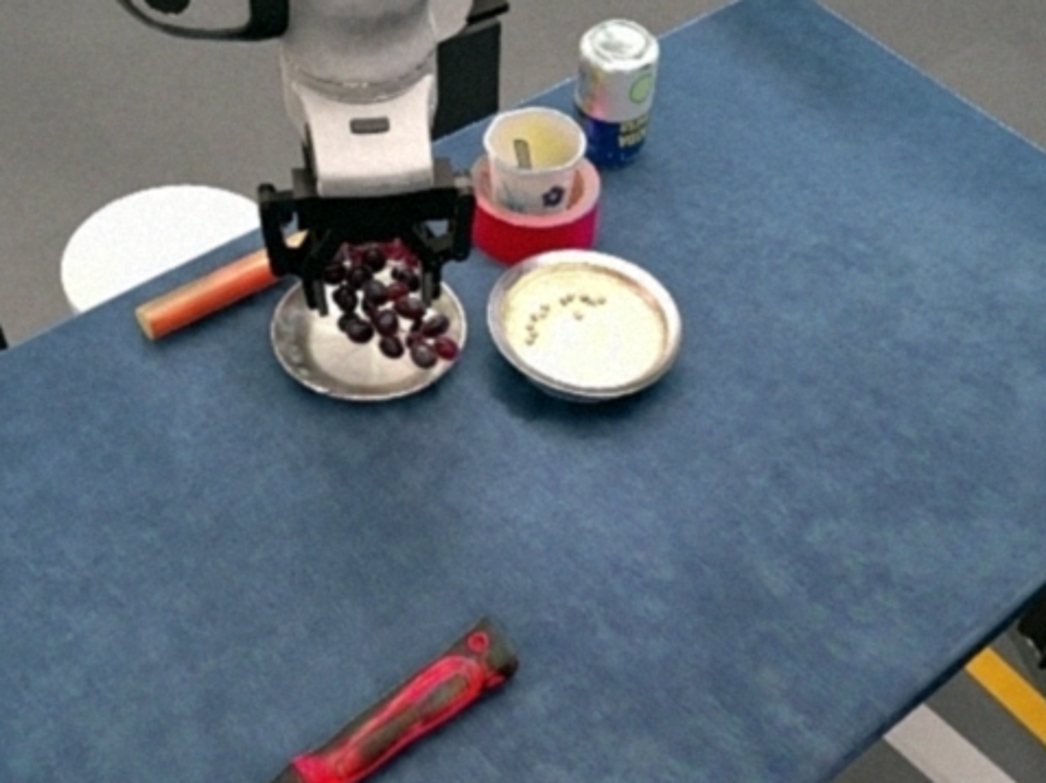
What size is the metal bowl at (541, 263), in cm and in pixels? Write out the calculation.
Physical size: about 13.8 cm
Edge pixels: (487, 325), (682, 325)
Size in the image = 682 - 487 = 195 px
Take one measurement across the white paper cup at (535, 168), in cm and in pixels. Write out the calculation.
Physical size: about 8.4 cm
Edge pixels: (535, 107), (535, 215)
Size in the image = 215 - 107 = 108 px
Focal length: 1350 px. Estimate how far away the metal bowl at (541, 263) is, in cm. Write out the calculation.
Depth = focal length * physical size / size in the image = 1350 * 13.8 / 195 = 95.5 cm
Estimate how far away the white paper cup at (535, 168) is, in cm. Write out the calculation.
Depth = focal length * physical size / size in the image = 1350 * 8.4 / 108 = 105.0 cm
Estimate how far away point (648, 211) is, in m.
1.082
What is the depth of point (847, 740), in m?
0.805
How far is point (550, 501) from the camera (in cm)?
90.0
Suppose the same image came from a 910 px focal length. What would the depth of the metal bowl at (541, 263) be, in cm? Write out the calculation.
Depth = focal length * physical size / size in the image = 910 * 13.8 / 195 = 64.4 cm
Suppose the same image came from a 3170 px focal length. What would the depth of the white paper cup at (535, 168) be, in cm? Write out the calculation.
Depth = focal length * physical size / size in the image = 3170 * 8.4 / 108 = 246.6 cm
